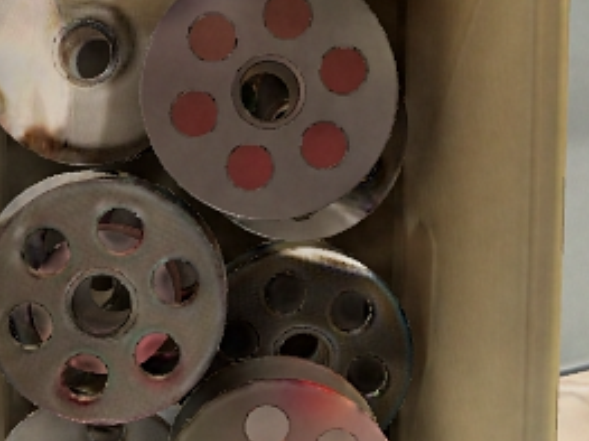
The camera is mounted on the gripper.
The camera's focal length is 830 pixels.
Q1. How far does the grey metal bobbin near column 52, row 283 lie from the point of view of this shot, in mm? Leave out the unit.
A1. 85

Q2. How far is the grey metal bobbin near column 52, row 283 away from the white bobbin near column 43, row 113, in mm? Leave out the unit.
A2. 21

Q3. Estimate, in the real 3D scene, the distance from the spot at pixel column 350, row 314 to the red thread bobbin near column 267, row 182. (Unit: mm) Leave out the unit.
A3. 23

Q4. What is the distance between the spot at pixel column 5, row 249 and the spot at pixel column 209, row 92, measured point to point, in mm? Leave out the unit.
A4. 27

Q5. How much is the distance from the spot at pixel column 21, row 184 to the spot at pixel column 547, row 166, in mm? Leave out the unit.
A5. 66

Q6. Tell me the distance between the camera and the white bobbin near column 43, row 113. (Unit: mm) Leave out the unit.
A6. 94

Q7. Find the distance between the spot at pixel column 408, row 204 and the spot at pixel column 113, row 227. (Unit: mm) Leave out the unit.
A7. 38

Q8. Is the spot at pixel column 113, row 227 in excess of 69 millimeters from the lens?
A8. Yes

